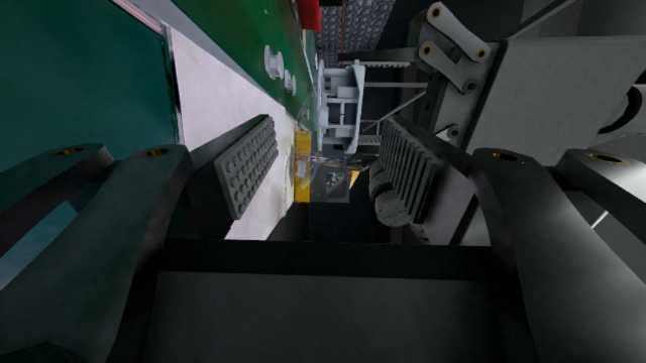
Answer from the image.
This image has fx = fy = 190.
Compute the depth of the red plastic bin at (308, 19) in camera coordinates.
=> 896 mm
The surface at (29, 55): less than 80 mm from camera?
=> no
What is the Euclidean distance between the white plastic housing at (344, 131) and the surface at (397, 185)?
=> 79 mm
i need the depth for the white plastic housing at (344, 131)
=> 143 mm
